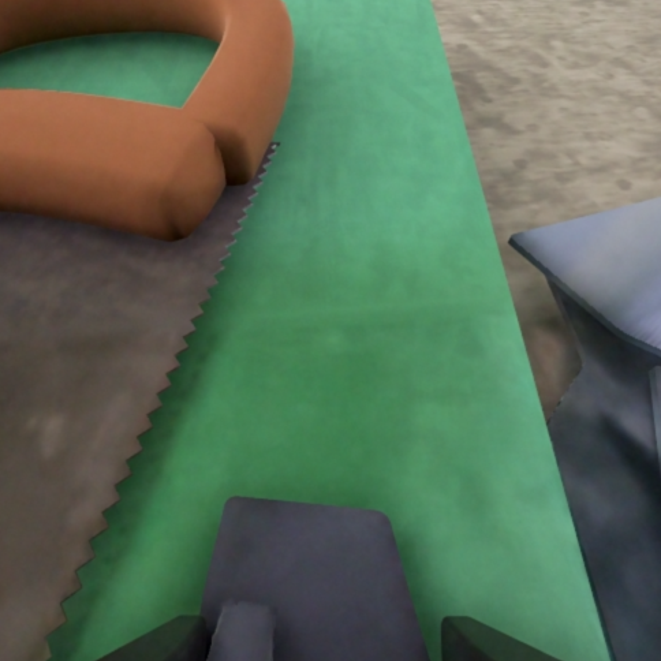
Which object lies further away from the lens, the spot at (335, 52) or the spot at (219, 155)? The spot at (335, 52).
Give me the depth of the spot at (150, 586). 0.080 meters.
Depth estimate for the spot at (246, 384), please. 0.102 meters.
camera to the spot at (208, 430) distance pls 0.095 meters.
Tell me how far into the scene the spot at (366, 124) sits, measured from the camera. 0.158 meters.
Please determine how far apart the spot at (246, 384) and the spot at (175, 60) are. 0.145 meters.
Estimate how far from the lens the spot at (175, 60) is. 0.177 meters.
